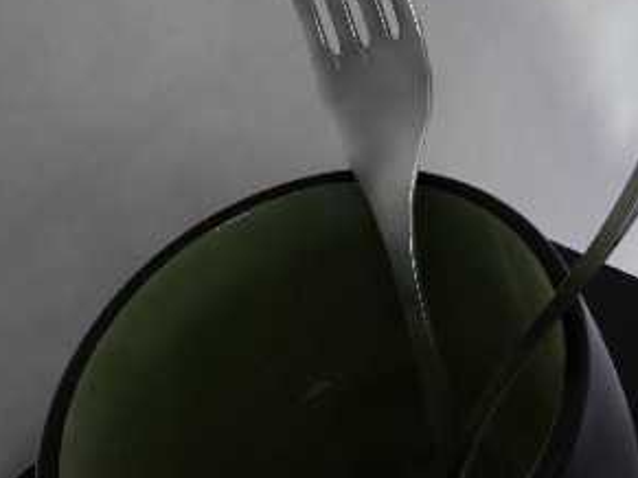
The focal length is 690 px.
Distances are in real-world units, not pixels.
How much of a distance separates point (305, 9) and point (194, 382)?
85mm

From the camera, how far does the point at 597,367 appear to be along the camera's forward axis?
97mm

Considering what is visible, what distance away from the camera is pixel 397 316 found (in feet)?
0.592

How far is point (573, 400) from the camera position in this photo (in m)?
0.090

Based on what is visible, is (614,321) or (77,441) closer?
(77,441)

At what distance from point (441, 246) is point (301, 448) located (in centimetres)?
7.8

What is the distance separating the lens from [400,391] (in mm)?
197

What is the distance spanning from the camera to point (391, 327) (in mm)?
184

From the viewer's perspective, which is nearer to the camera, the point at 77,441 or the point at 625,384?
the point at 77,441

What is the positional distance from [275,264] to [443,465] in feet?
0.188

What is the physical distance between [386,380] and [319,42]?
10.2 cm

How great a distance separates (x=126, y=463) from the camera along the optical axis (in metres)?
0.141

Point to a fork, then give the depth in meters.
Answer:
(367, 86), 0.131 meters

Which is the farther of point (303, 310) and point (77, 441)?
point (303, 310)

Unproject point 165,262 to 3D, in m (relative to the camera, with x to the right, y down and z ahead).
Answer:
(-0.028, 0.004, 0.138)

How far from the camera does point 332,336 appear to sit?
184 millimetres

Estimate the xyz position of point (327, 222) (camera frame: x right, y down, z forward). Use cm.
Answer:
(0.3, -0.4, 15.1)

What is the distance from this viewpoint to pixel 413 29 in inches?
4.86
